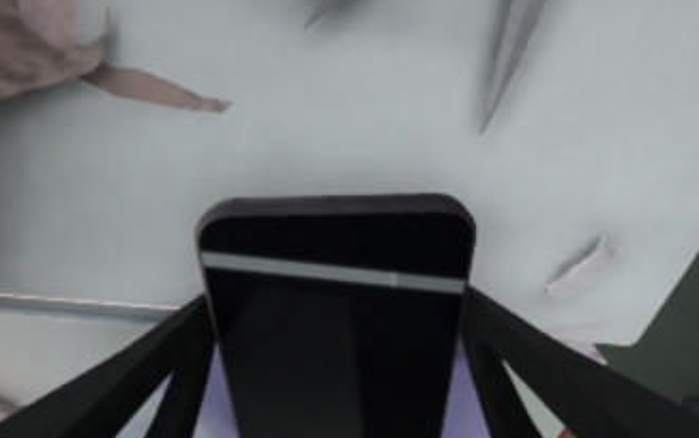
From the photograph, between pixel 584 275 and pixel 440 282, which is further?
pixel 584 275

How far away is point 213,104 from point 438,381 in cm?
11.7

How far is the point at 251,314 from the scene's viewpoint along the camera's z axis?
3.94 inches

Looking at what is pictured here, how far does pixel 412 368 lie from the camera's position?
11.4 centimetres

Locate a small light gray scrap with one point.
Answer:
(599, 258)

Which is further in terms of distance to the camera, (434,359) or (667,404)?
(434,359)

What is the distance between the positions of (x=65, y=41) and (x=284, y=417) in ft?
0.453

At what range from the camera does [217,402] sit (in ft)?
0.519

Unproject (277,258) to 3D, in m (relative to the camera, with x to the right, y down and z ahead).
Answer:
(-0.020, 0.011, 0.091)

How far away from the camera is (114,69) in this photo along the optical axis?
91mm

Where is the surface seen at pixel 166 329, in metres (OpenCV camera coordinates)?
(-0.045, 0.026, 0.080)

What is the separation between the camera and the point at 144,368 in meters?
0.069

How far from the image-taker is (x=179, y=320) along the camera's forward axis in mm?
84

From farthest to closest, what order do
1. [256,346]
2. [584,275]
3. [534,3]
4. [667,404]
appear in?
[584,275], [256,346], [534,3], [667,404]

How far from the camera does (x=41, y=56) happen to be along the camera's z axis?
0.276 ft

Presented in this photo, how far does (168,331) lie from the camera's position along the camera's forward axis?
0.258ft

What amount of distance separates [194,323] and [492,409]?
0.082 meters
